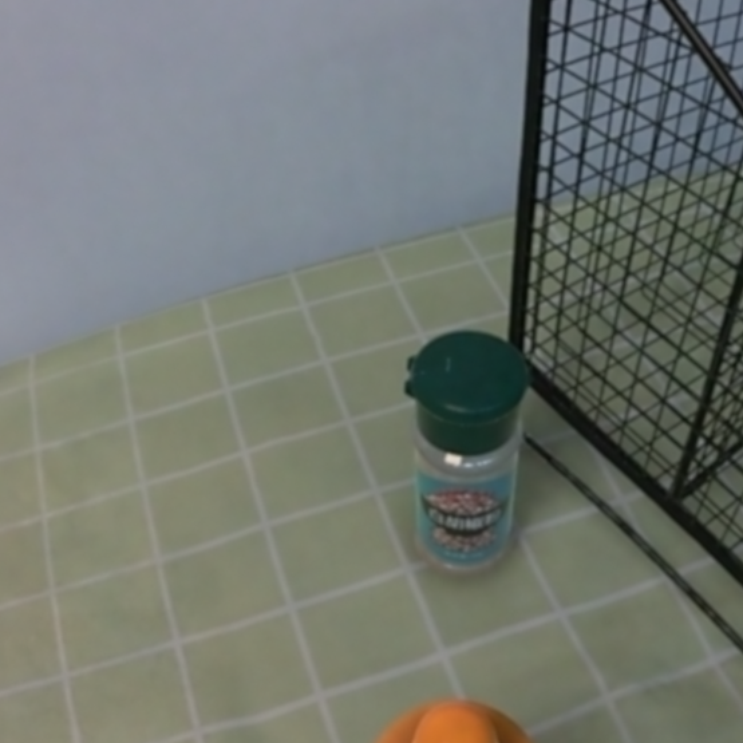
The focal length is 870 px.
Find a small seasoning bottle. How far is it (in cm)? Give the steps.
Position in the image: (477, 508)
Opposite edges: (416, 494), (513, 496)
Size in the image = sqrt((513 - 416)^2 + (496 - 494)^2) = 97 px
Actual size ≈ 3.4 cm
Depth = focal length * actual size / size in the image = 870 * 3.4 / 97 = 30.5 cm
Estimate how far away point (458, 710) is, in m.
0.12
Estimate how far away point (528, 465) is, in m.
0.37
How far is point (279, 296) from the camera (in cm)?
43.1
